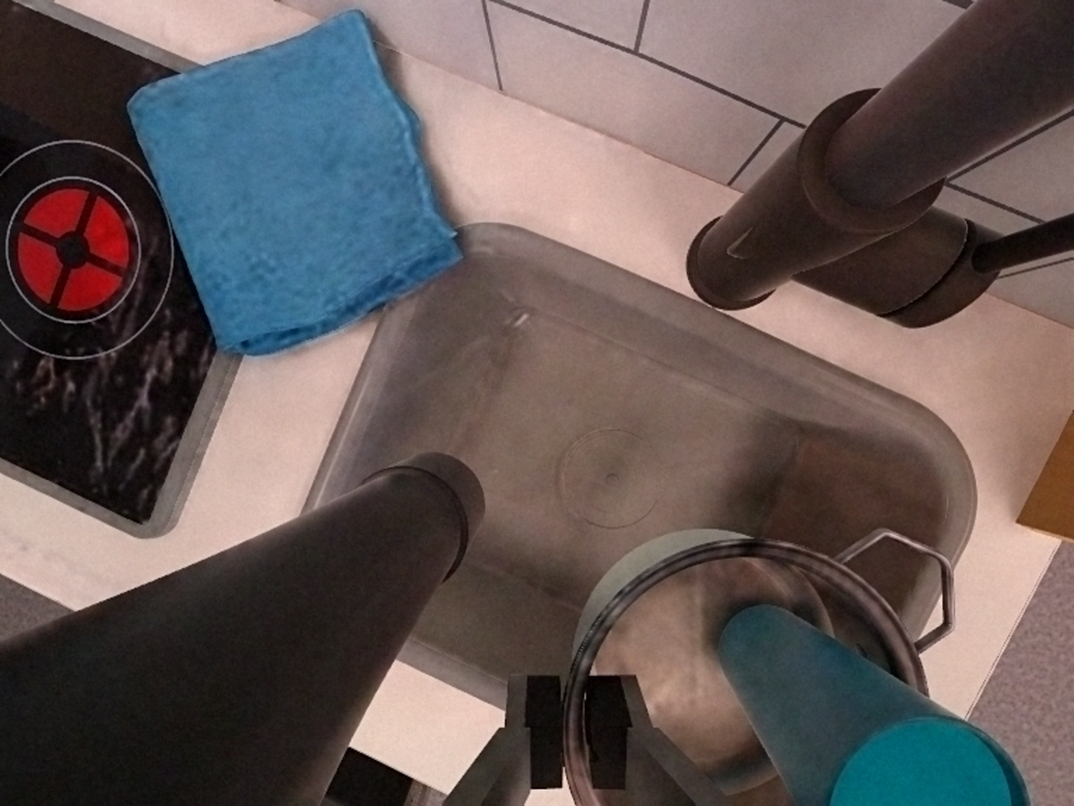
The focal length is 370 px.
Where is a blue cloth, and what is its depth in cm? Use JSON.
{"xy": [295, 184], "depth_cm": 14.3}
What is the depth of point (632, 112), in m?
0.13
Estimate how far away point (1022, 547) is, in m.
0.14
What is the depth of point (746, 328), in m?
0.14
